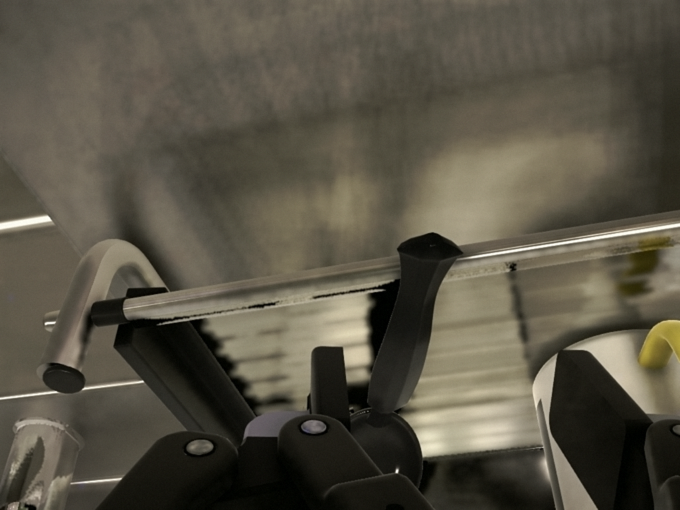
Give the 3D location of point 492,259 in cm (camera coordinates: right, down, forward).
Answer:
(5.5, 0.2, 25.5)

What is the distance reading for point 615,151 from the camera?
30.2 cm

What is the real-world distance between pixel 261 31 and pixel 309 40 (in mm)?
18

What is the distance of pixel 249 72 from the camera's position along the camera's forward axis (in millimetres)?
271

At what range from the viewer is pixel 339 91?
0.278 m

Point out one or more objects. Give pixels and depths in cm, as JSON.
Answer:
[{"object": "black spoon", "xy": [400, 344], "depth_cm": 27.8}]

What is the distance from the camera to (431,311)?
0.269 m

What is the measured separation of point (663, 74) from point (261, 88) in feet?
0.513

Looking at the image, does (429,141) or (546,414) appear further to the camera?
(546,414)

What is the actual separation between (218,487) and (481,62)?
0.681 ft

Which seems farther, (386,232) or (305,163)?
(386,232)

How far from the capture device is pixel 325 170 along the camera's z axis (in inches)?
12.21

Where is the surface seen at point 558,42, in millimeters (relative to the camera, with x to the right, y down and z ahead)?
(81, -79, 261)

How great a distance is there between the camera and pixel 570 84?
0.903 feet

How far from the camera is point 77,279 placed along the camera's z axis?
0.297 metres

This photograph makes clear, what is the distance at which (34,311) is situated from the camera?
1.691ft

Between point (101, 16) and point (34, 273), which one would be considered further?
point (34, 273)

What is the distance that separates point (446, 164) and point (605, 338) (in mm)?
107
